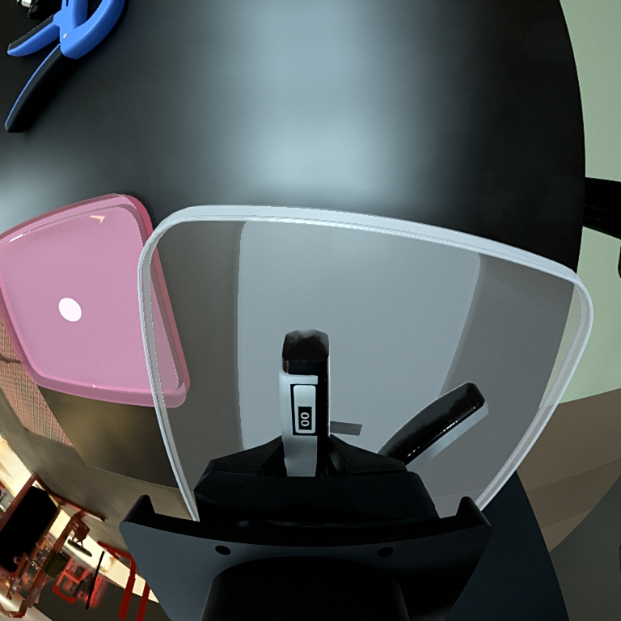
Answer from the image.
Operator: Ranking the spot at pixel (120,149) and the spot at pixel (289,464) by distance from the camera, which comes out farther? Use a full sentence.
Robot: From the camera's viewpoint, the farther of the spot at pixel (120,149) and the spot at pixel (289,464) is the spot at pixel (120,149).
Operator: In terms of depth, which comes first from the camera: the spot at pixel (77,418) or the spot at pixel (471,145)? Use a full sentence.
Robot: Of the spot at pixel (77,418) and the spot at pixel (471,145), the shallower in depth is the spot at pixel (471,145).
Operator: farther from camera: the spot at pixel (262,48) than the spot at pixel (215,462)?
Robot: Yes.
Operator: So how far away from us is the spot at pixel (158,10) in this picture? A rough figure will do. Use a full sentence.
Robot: Relative to the camera, the spot at pixel (158,10) sits at a depth of 13 centimeters.
